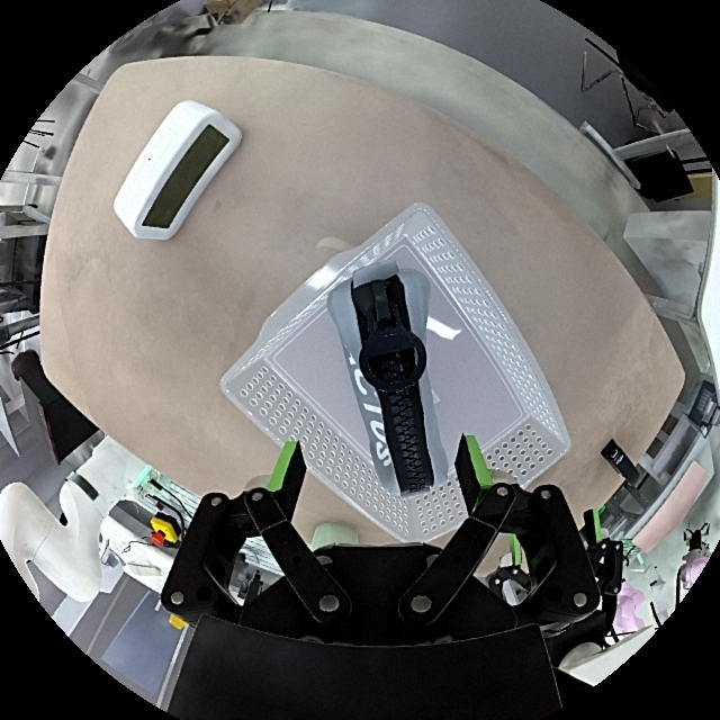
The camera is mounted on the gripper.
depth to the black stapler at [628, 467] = 284 millimeters
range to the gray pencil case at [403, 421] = 189 millimeters
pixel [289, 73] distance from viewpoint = 176 millimeters
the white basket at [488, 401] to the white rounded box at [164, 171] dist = 398 millimeters
